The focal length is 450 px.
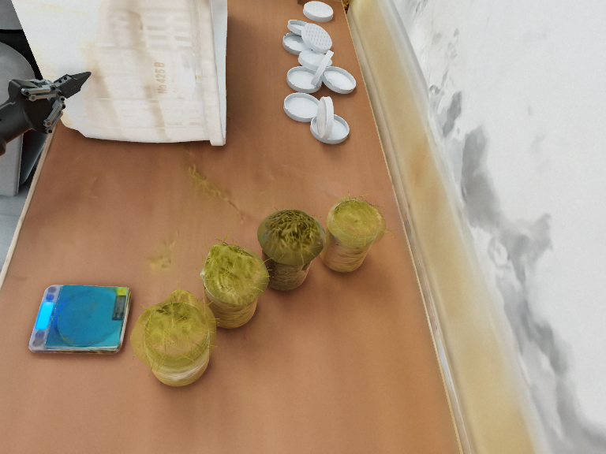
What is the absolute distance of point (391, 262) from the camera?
0.847 metres

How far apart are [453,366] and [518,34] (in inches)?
20.96

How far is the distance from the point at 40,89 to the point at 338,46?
2.636ft

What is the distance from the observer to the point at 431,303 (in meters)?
0.855

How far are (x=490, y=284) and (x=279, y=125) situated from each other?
56.9 centimetres

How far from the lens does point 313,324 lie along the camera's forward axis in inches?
29.42

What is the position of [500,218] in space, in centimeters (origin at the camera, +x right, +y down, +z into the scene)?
(29.3, -1.2, 66.6)

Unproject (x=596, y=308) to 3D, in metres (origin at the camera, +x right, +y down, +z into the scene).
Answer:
(0.324, 0.090, 0.496)

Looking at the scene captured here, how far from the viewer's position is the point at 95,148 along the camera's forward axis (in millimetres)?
885

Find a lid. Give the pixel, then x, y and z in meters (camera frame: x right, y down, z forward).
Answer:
(293,102), at (-0.022, -0.297, 1.066)

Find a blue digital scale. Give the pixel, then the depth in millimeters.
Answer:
(68, 311), 671 millimeters

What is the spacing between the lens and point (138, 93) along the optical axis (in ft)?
2.660

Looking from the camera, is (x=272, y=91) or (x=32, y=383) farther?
(x=272, y=91)

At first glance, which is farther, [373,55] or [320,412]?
[373,55]

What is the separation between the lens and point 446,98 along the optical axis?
840 mm

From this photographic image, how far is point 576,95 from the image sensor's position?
0.534 metres

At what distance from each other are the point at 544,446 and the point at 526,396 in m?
0.060

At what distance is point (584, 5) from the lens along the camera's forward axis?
1.725 ft

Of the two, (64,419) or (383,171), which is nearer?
(64,419)
